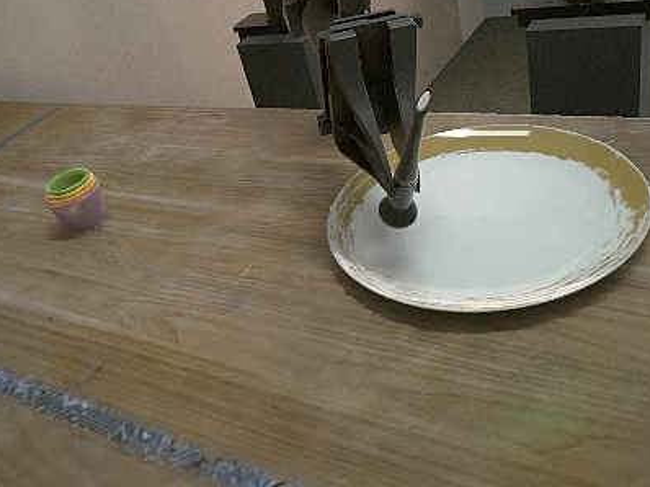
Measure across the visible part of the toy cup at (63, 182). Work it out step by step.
Real size ≈ 5.0 cm
Edge pixels: (45, 192), (89, 170)
Size in the image = √((89 − 45)² + (192 − 170)²) = 49 px
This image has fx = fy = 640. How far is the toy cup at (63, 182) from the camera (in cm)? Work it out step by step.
Depth = focal length × real size / size in the image = 640 × 5.0 / 49 = 65.3 cm
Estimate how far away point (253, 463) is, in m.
0.403
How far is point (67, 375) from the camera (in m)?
0.516
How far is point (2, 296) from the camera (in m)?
0.637
